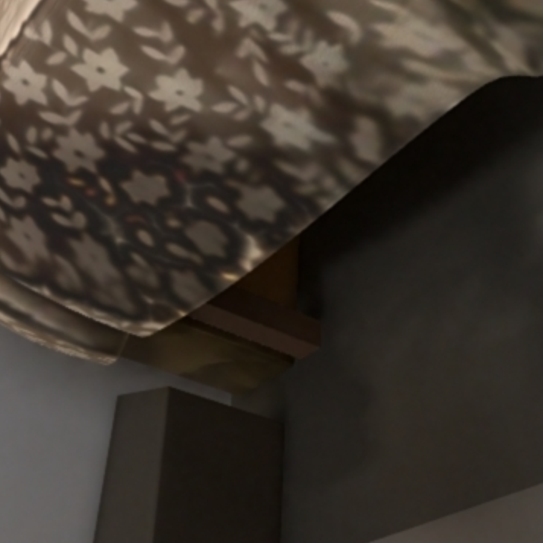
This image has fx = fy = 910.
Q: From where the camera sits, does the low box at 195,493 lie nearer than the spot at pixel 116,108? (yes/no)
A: no
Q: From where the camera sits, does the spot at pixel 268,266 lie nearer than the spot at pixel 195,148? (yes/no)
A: no
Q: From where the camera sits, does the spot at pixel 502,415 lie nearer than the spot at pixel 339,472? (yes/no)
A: yes
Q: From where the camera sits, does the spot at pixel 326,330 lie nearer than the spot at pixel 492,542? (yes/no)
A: no
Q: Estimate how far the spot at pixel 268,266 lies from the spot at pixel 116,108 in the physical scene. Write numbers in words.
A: eighteen inches
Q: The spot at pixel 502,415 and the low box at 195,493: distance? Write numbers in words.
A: thirteen inches
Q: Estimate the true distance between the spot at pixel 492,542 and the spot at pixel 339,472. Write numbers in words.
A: nine inches
